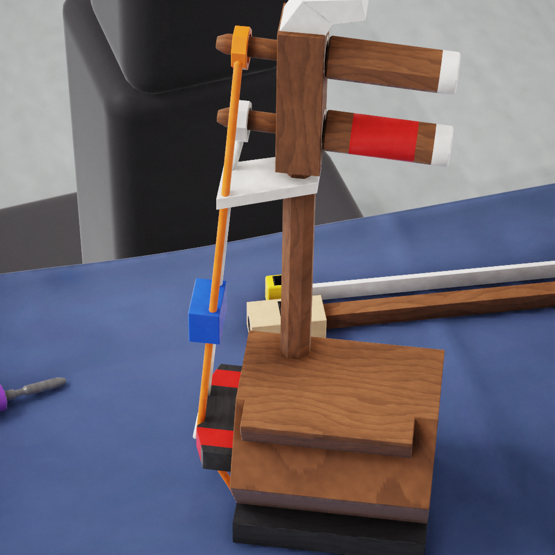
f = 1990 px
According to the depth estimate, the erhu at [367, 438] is 84.8 cm from the camera.
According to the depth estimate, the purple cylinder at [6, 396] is 96.7 cm from the camera.
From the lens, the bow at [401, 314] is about 101.3 cm away.
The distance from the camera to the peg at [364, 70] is 76.0 cm.
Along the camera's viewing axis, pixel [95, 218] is 148.3 cm out.
